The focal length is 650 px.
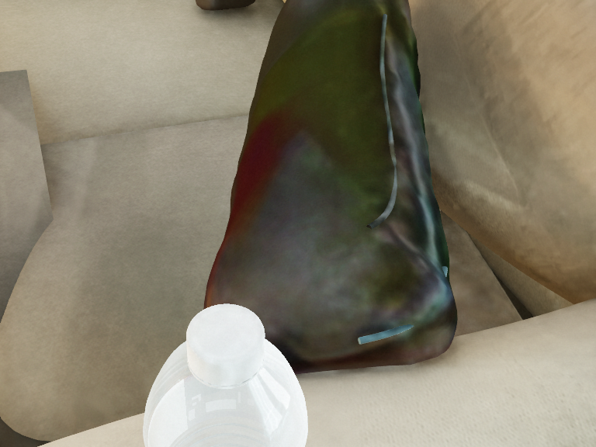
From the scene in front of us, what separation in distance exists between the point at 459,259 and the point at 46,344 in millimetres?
525

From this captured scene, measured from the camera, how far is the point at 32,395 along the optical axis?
2.229ft

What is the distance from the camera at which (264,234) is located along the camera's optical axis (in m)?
0.474

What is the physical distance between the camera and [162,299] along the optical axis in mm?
764

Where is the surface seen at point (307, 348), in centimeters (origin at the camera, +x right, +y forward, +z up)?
(0.7, 46.8, -9.0)

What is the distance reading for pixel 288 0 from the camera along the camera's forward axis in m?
0.729

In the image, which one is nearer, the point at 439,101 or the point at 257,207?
the point at 257,207

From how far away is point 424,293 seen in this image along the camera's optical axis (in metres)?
0.430

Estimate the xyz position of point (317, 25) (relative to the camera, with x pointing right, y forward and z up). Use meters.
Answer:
(0.020, 0.645, 0.197)

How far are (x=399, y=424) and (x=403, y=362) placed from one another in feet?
0.205

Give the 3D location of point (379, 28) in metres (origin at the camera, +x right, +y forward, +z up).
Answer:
(0.080, 0.637, 0.192)

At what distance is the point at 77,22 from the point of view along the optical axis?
115.5 centimetres

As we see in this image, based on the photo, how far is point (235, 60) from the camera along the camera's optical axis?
112.2cm

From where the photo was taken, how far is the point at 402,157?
53.3 cm

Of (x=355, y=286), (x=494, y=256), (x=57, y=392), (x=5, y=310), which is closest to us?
(x=355, y=286)

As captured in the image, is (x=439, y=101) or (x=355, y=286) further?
(x=439, y=101)

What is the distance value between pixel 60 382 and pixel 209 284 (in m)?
0.266

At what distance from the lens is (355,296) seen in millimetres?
425

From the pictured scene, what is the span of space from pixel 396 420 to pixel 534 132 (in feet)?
1.161

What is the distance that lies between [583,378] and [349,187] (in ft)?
0.689

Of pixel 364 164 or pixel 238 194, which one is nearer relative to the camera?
pixel 364 164

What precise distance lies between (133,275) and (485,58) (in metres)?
0.477

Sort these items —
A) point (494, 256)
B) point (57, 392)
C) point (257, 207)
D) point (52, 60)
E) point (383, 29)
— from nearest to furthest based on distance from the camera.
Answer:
point (257, 207) → point (383, 29) → point (57, 392) → point (494, 256) → point (52, 60)
